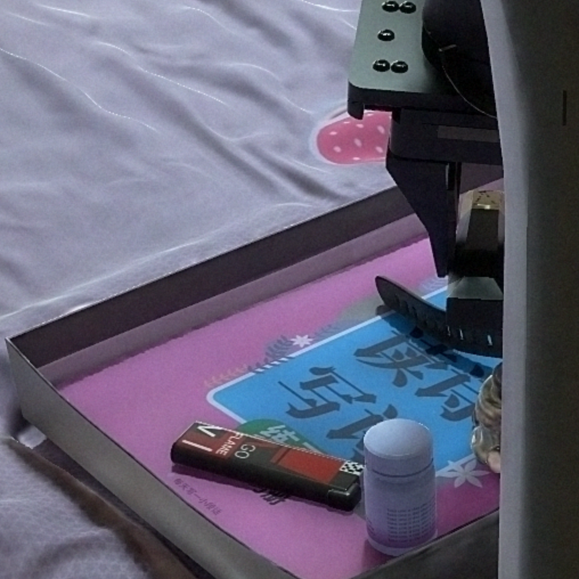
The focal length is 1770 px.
Prompt: Estimate depth: the white pill bottle @ (405, 527). Use millimetres.
Response: Approximately 654 mm.

Prompt: Please tell me the depth of pixel (151, 461) as seen from the camera. Use millimetres.
Response: Estimated at 727 mm.

Prompt: In terms of distance to the camera, which is greater: the shallow rectangular tray @ (331, 238) or the red black lighter @ (272, 461)?
Response: The shallow rectangular tray is more distant.

